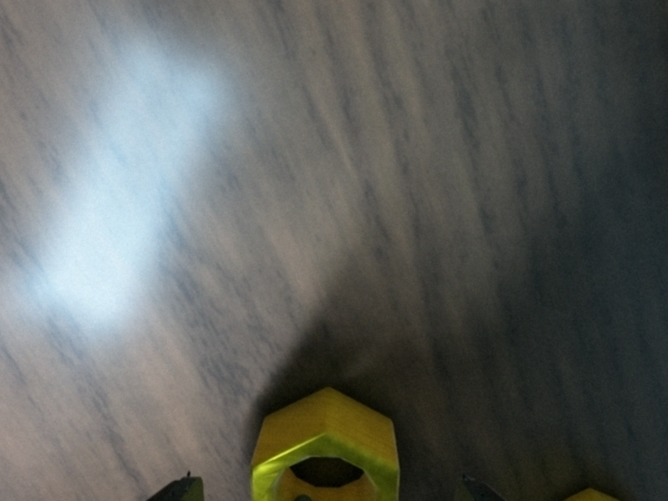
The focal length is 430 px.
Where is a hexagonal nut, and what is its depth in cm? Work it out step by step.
Position in the image: (366, 430)
Opposite edges: (256, 444), (395, 444)
Apparent size = 395 − 256 = 139 px
Actual size ≈ 2.9 cm
Distance = focal length × actual size / apparent size = 430 × 2.9 / 139 = 9.0 cm
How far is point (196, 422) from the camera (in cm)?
10.2
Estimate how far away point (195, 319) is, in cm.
9.5
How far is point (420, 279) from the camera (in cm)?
9.2
